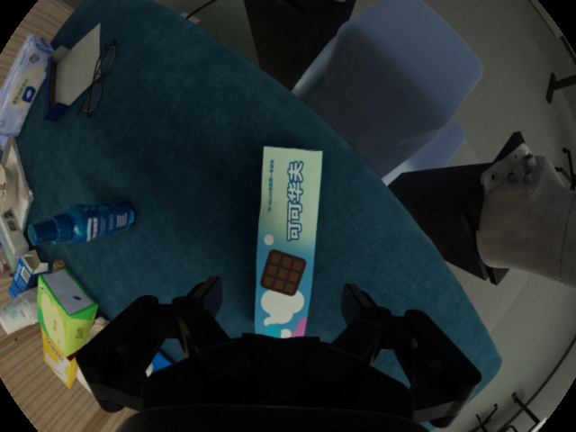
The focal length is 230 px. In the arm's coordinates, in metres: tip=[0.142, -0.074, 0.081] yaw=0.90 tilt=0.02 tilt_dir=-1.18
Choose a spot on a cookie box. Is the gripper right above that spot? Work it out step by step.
Cookie box: pixel (294, 277)
Where the gripper would land: (284, 263)
Gap right in the picture ≈ 0.011 m
Gap up in the picture ≈ -0.013 m
Picture right, in the arm's axes = (cos(yaw), sin(yaw)) = (cos(0.90), sin(0.90)) = (0.622, 0.783)
Picture up, in the arm's axes = (-sin(yaw), cos(yaw)) = (-0.783, 0.622)
Move = gap right × picture right + gap up × picture up = 0.011 × (0.622, 0.783) + (-0.013) × (-0.783, 0.622) = (0.017, 0.001) m
Target = tip + move = (0.142, -0.074) + (0.017, 0.001) = (0.159, -0.073) m
Distance to move = √(0.017² + 0.001²) = 0.017 m
Lined up (within 0.02 m)? 0.017 < 0.02, so yes
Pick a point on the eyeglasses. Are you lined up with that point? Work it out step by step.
Eyeglasses: pixel (105, 56)
Where the gripper would land: (284, 263)
Gap right in the picture ≈ -0.310 m
Gap up in the picture ≈ 0.285 m
Picture right, in the arm's axes = (cos(yaw), sin(yaw)) = (cos(0.90), sin(0.90)) = (0.622, 0.783)
Picture up, in the arm's axes = (-sin(yaw), cos(yaw)) = (-0.783, 0.622)
Move = gap right × picture right + gap up × picture up = -0.310 × (0.622, 0.783) + 0.285 × (-0.783, 0.622) = (-0.416, -0.065) m
Target = tip + move = (0.142, -0.074) + (-0.416, -0.065) = (-0.274, -0.139) m
Distance to move = √((-0.416)² + (-0.065)²) = 0.421 m
Lined up (within 0.02 m)? 0.421 ≥ 0.02, so no
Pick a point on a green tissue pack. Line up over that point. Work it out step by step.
Green tissue pack: pixel (58, 292)
Where the gripper would land: (284, 263)
Gap right in the picture ≈ -0.357 m
Gap up in the picture ≈ -0.096 m
Picture right, in the arm's axes = (cos(yaw), sin(yaw)) = (cos(0.90), sin(0.90)) = (0.622, 0.783)
Picture up, in the arm's axes = (-sin(yaw), cos(yaw)) = (-0.783, 0.622)
Move = gap right × picture right + gap up × picture up = -0.357 × (0.622, 0.783) + (-0.096) × (-0.783, 0.622) = (-0.147, -0.339) m
Target = tip + move = (0.142, -0.074) + (-0.147, -0.339) = (-0.005, -0.413) m
Distance to move = √((-0.147)² + (-0.339)²) = 0.369 m
Lined up before the move (within 0.02 m)? 0.369 ≥ 0.02, so no
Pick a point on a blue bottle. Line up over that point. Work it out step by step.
Blue bottle: pixel (113, 213)
Where the gripper would land: (284, 263)
Gap right in the picture ≈ -0.200 m
Gap up in the picture ≈ 0.037 m
Picture right, in the arm's axes = (cos(yaw), sin(yaw)) = (cos(0.90), sin(0.90)) = (0.622, 0.783)
Picture up, in the arm's axes = (-sin(yaw), cos(yaw)) = (-0.783, 0.622)
Move = gap right × picture right + gap up × picture up = -0.200 × (0.622, 0.783) + 0.037 × (-0.783, 0.622) = (-0.153, -0.134) m
Target = tip + move = (0.142, -0.074) + (-0.153, -0.134) = (-0.011, -0.208) m
Distance to move = √((-0.153)² + (-0.134)²) = 0.203 m
Lined up before the move (within 0.02 m)? 0.203 ≥ 0.02, so no
